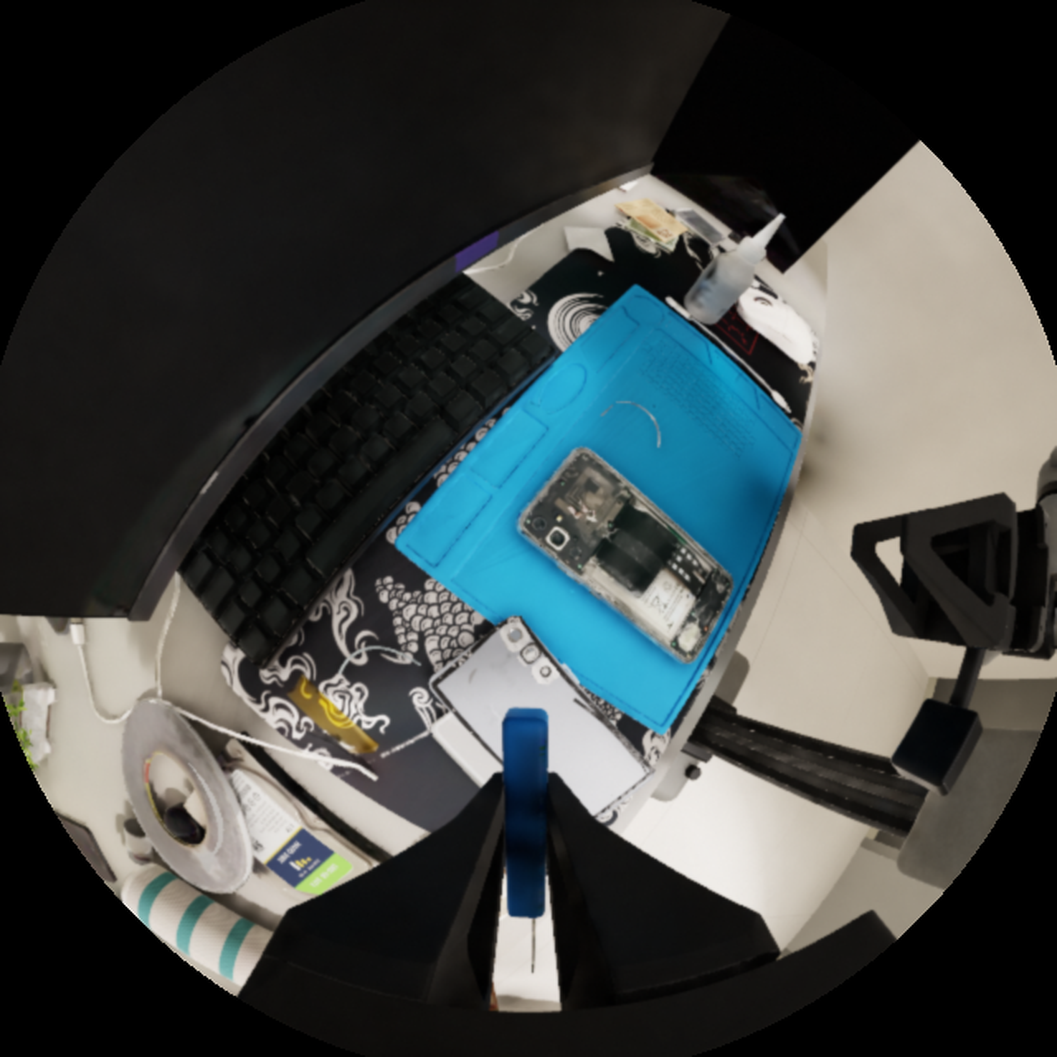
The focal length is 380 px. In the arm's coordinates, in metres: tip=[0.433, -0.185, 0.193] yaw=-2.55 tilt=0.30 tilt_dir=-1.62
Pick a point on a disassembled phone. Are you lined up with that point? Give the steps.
Disassembled phone: pixel (583, 517)
Where the gripper would land: (487, 687)
Error right in the image ≈ 0.063 m
Error up in the image ≈ 0.107 m
Image right, in the arm's axes = (cos(yaw), sin(yaw)) = (cos(-2.55), sin(-2.55)) = (-0.830, -0.558)
Image up, in the arm's axes = (-sin(yaw), cos(yaw)) = (0.558, -0.830)
Move = error right * image right + error up * image up = 0.063 * (-0.830, -0.558) + 0.107 * (0.558, -0.830) = (0.007, -0.124) m
New position = tip + move = (0.433, -0.185) + (0.007, -0.124) = (0.440, -0.309) m
Length of the move = sqrt(0.007^2 + (-0.124)^2) = 0.124 m
Lined up (within 0.02 m)? 0.124 >= 0.02, so no
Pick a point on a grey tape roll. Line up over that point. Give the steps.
Grey tape roll: pixel (185, 748)
Where the gripper would land: (487, 687)
Error right in the image ≈ -0.221 m
Error up in the image ≈ -0.069 m
Image right, in the arm's axes = (cos(yaw), sin(yaw)) = (cos(-2.55), sin(-2.55)) = (-0.830, -0.558)
Image up, in the arm's axes = (-sin(yaw), cos(yaw)) = (0.558, -0.830)
Move = error right * image right + error up * image up = -0.221 * (-0.830, -0.558) + (-0.069) * (0.558, -0.830) = (0.145, 0.181) m
New position = tip + move = (0.433, -0.185) + (0.145, 0.181) = (0.578, -0.004) m
Length of the move = sqrt(0.145^2 + 0.181^2) = 0.232 m
Already lined up (within 0.02 m)? 0.232 >= 0.02, so no
